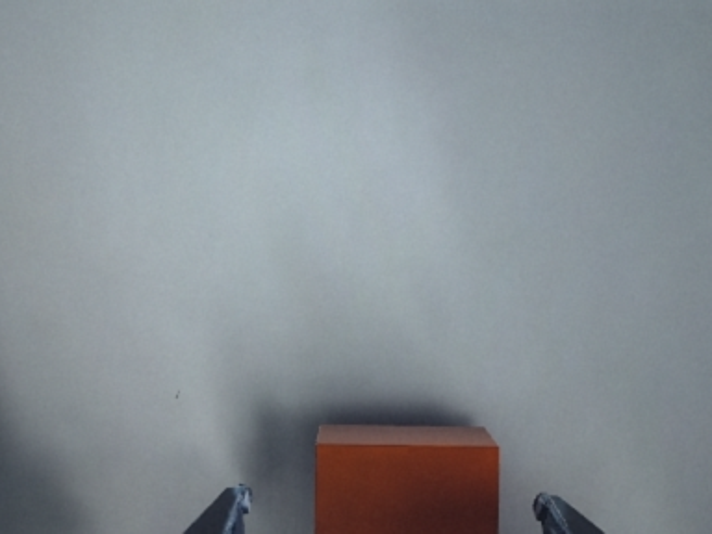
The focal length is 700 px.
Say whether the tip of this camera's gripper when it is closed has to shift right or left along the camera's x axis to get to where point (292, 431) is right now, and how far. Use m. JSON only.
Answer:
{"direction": "left", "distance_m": 0.019}

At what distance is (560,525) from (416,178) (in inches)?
2.59

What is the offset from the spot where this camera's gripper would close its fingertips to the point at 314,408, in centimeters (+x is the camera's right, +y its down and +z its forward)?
(-1.5, -1.3, 1.4)

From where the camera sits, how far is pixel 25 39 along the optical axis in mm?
131

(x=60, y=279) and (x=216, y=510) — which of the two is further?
(x=60, y=279)

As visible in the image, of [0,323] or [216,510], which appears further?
[0,323]

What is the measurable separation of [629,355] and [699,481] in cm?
2.9

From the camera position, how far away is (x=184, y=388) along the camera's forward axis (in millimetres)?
135

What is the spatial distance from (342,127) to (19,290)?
2.74 inches

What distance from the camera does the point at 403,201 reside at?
0.13 m

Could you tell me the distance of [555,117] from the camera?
0.13 m

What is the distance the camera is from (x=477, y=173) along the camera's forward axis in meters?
0.13

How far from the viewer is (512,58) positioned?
13.1 centimetres

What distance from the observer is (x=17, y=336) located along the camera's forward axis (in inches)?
5.32

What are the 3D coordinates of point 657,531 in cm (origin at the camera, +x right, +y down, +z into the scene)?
(5.9, 5.2, 13.7)

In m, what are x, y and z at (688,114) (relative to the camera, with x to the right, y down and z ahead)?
(0.063, -0.029, 0.132)

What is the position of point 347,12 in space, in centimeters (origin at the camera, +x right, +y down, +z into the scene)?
(-0.2, -4.8, 13.1)

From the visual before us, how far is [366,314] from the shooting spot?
13.4 centimetres

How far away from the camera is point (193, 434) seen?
136mm

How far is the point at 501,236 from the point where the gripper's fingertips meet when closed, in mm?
52

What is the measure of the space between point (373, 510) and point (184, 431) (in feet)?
0.13

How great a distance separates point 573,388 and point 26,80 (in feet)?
0.39

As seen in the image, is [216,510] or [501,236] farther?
[501,236]

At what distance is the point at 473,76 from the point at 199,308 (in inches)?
2.70
